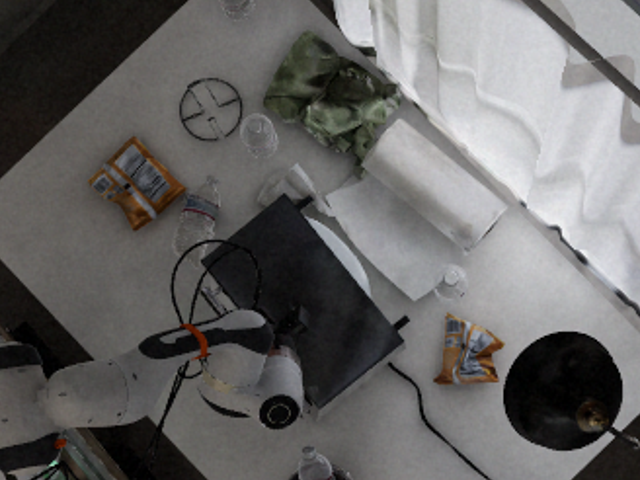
Quick one: depth of the orange snack bag seen at (153, 194)? No need to be exact.
4.3 m
What depth does the camera see the paper towel roll seen at (397, 213) at? No need to be exact.
4.3 m
Which one is farther, camera-wise: the black lamp seen at (553, 395) or point (194, 369)?
point (194, 369)
The green cloth seen at (334, 108) from the orange snack bag seen at (153, 194), distance? No need to be exact.
0.4 m
